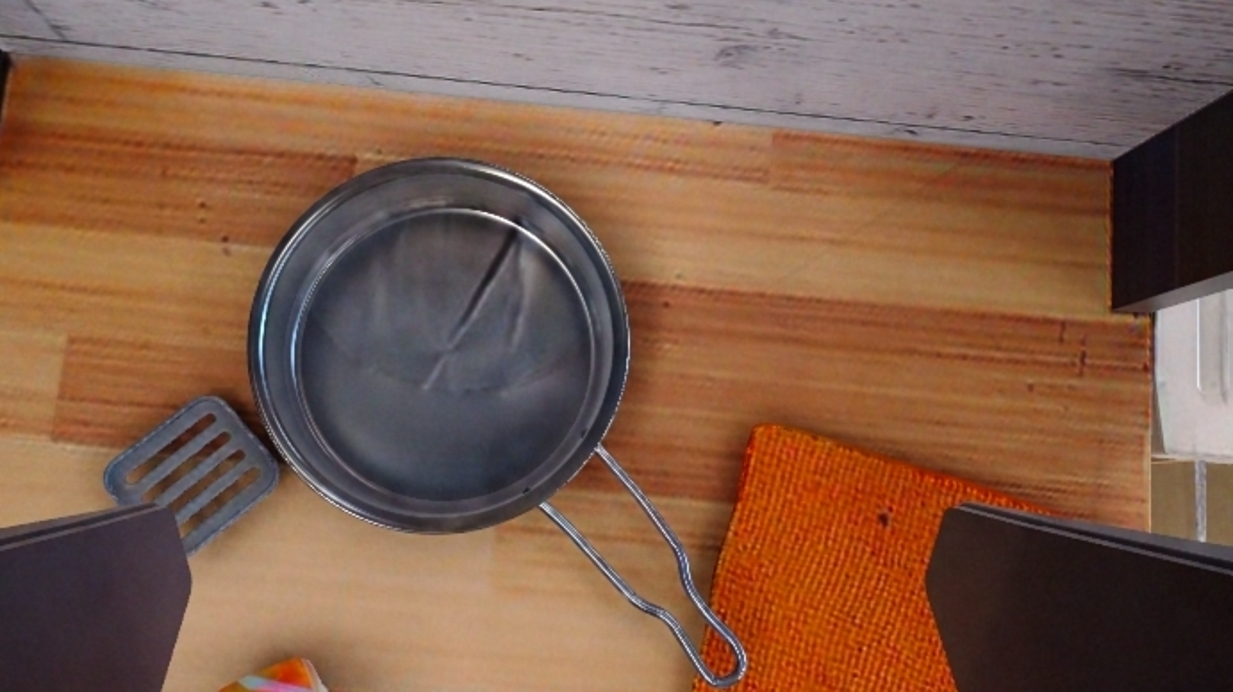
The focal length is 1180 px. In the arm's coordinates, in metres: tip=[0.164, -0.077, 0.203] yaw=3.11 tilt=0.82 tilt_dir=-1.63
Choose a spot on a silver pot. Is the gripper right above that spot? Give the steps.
Silver pot: pixel (400, 409)
Where the gripper would land: (535, 514)
Offset right in the image ~ -0.038 m
Offset up in the image ~ 0.030 m
Image right, in the arm's axes = (cos(yaw), sin(yaw)) = (cos(3.11), sin(3.11)) = (-1.000, 0.032)
Image up, in the arm's axes = (-sin(yaw), cos(yaw)) = (-0.032, -1.000)
Move = offset right * image right + offset up * image up = -0.038 * (-1.000, 0.032) + 0.030 * (-0.032, -1.000) = (0.037, -0.031) m
Goal = tip + move = (0.164, -0.077) + (0.037, -0.031) = (0.201, -0.108) m
Length of the move = sqrt(0.037**2 + (-0.031)**2) = 0.048 m
Lined up (within 0.02 m)? 0.048 >= 0.02, so no
